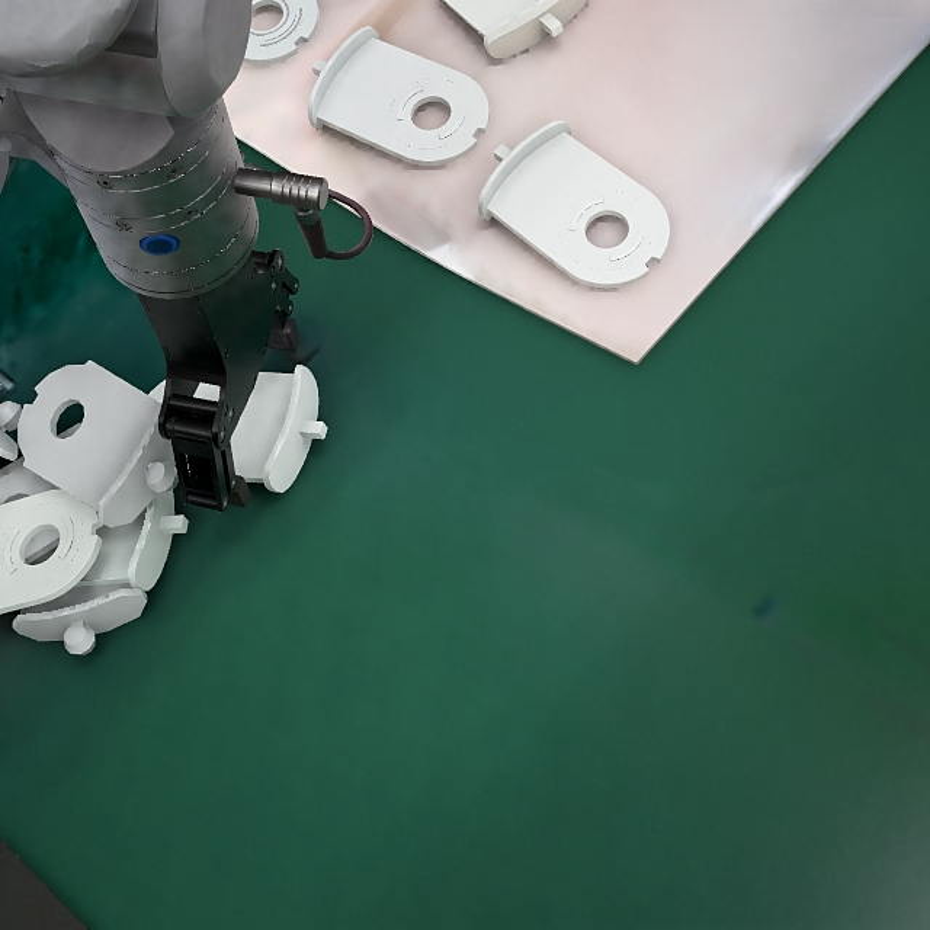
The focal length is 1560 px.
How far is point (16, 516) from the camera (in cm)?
68.4
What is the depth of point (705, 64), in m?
0.74
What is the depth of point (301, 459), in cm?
69.3
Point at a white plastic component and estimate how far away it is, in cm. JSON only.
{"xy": [87, 470], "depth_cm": 67.5}
